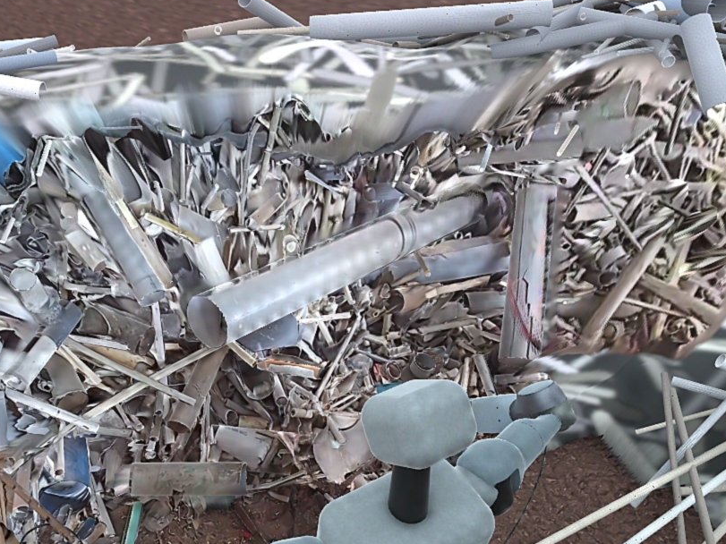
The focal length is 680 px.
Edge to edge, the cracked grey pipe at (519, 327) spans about 0.14 metres.
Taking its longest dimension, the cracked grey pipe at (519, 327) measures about 0.74 metres.
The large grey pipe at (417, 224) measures 0.17 metres across.
